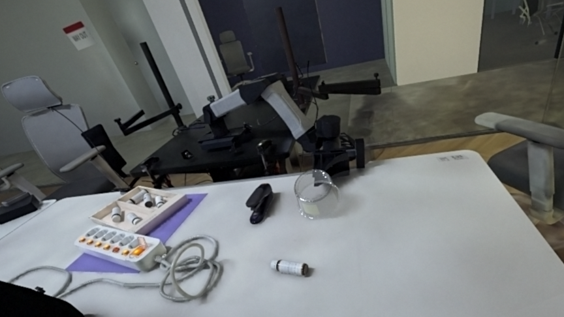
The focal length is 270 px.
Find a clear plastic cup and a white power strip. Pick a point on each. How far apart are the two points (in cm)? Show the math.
Clear plastic cup: at (312, 196), depth ~ 65.1 cm
White power strip: at (145, 253), depth ~ 65.6 cm
Difference across the image ~ 42.3 cm
Depth difference = 65.6 - 65.1 = 0.5 cm
Straight-line distance = sqrt(difference across the image**2 + depth difference**2) = sqrt(42.3**2 + 0.5**2) = 42.3 cm
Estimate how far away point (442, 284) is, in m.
0.476
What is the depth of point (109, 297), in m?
0.617
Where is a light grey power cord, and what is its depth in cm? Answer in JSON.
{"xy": [163, 283], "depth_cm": 58.2}
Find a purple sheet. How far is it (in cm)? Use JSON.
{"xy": [173, 220], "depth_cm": 83.0}
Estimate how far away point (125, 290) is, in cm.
62.6
